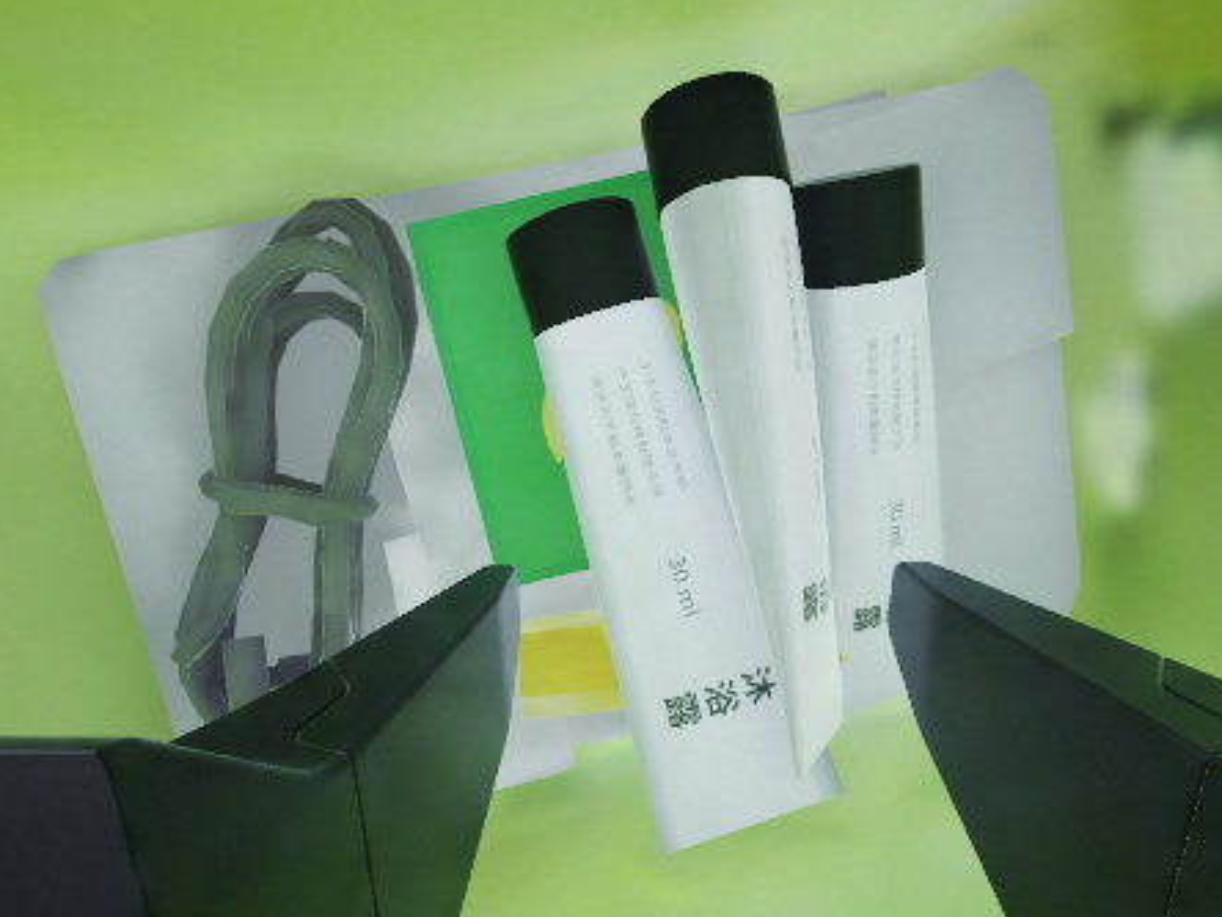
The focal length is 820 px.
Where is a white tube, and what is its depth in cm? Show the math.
Pixel: (763, 304)
Edge pixels: (720, 182), (831, 736)
Apparent size = √((831 − 720)² + (736 − 182)²) = 565 px
Physical size ≈ 9.6 cm
Distance from the camera = focal length × physical size ÷ apparent size = 820 × 9.6 ÷ 565 = 13.9 cm
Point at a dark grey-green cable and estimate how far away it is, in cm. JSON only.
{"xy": [246, 353], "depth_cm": 15.7}
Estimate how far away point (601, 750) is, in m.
0.191
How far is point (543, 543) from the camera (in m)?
0.172
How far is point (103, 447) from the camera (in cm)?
17.1
